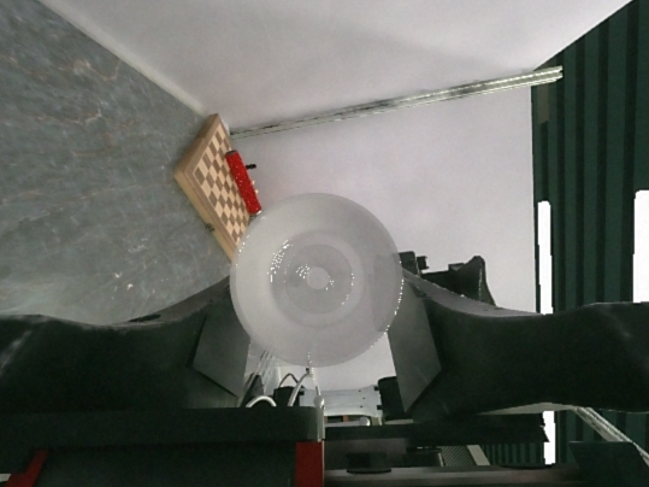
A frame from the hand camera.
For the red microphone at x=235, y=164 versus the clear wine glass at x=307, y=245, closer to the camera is the clear wine glass.
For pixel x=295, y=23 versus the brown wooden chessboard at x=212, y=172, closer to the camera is pixel x=295, y=23.
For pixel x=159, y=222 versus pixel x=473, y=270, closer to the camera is pixel x=473, y=270.
